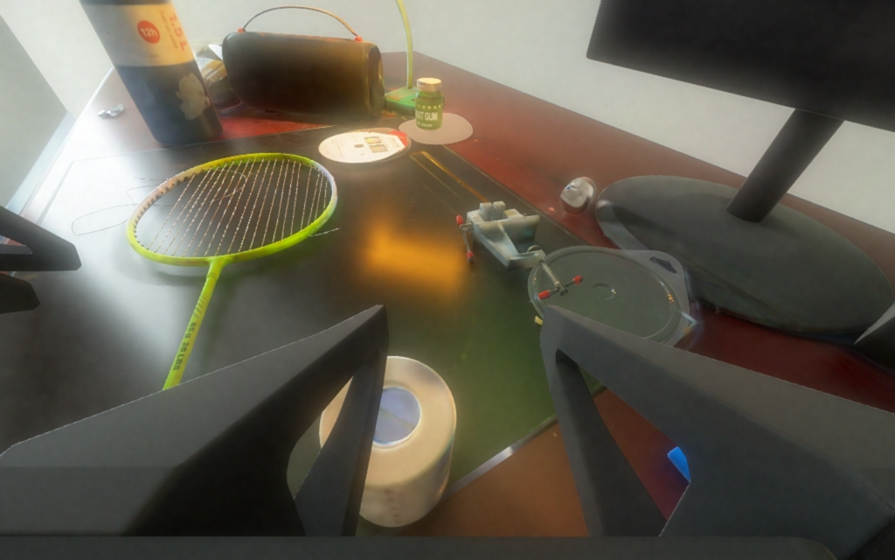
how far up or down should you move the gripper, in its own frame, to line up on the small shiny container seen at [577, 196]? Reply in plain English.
The up/down offset of the small shiny container seen at [577, 196] from the tool axis, in the gripper frame, is 2.7 centimeters down.

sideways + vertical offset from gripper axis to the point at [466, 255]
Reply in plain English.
The in-plane displacement from the gripper axis to the point at [466, 255] amounts to 1.3 centimeters right and 6.9 centimeters down.

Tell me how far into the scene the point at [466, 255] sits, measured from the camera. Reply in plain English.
In camera coordinates, the point at [466, 255] has a depth of 32.6 centimeters.

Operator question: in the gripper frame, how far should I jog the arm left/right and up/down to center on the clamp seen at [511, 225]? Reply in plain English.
The in-plane displacement from the gripper axis to the clamp seen at [511, 225] amounts to 5.8 centimeters right and 4.2 centimeters down.

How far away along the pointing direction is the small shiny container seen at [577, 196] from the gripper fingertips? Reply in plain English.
The small shiny container seen at [577, 196] lies ahead of the gripper tips, along the gripper axis, by 28.5 centimeters.

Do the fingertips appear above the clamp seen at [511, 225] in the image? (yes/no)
No.

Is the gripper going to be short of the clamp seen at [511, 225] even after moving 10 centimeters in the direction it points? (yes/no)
yes

